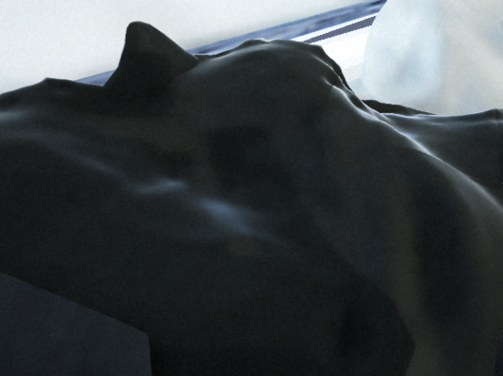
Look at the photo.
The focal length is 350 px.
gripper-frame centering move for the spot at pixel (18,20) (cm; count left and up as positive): +15, +10
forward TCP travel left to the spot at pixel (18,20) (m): 0.14
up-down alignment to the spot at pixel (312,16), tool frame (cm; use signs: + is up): +14
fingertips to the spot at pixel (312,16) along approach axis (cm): 28
